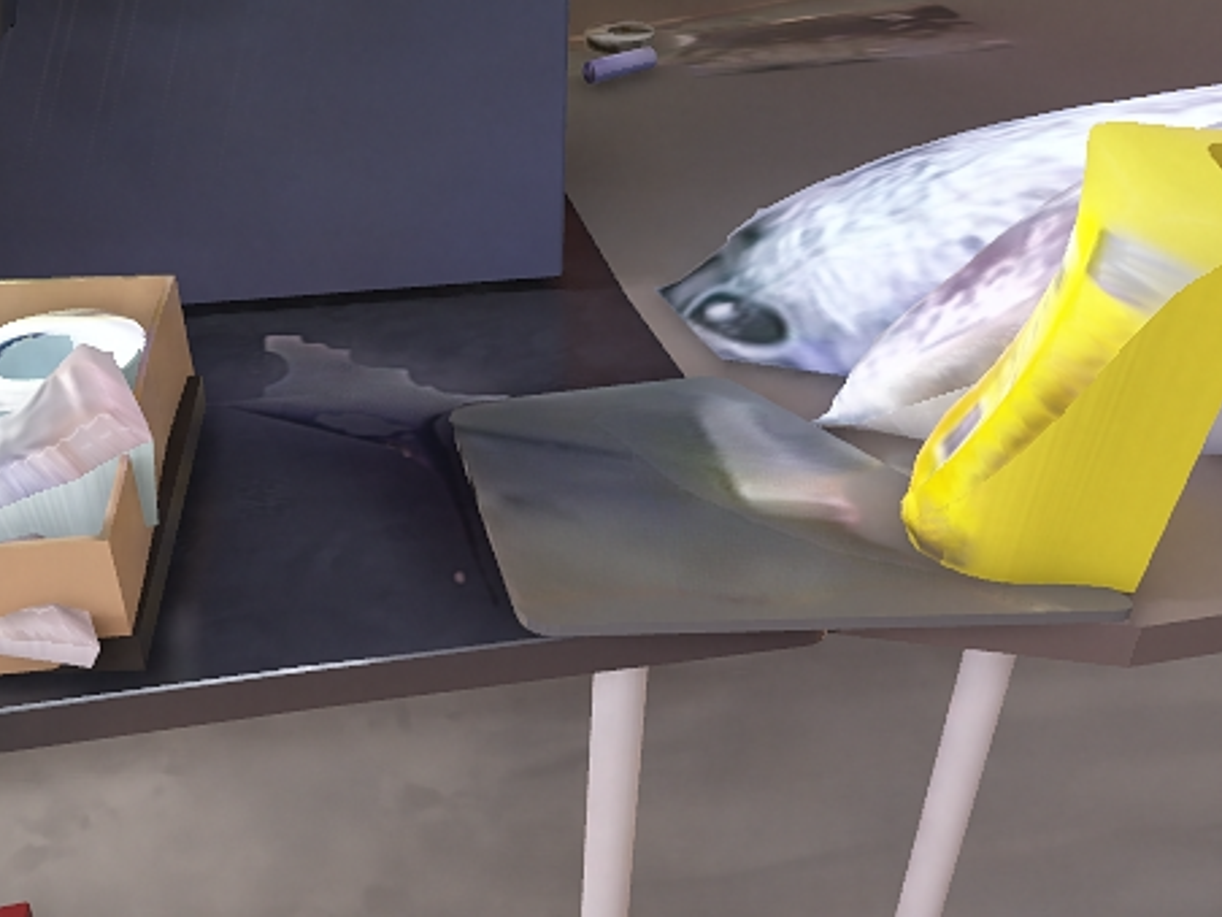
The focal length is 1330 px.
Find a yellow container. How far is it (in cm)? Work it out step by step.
Pixel: (1166, 274)
Edges: (999, 581), (1209, 130)
Size in pixels = √((1209 − 999)² + (581 − 130)²) = 497 px
Physical size ≈ 15.1 cm
Distance = focal length × physical size / size in pixels = 1330 × 15.1 / 497 = 40.4 cm
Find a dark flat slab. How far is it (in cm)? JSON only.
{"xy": [725, 463], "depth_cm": 49.8}
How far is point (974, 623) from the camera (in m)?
0.430
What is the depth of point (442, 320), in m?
0.603
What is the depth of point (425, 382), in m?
0.559
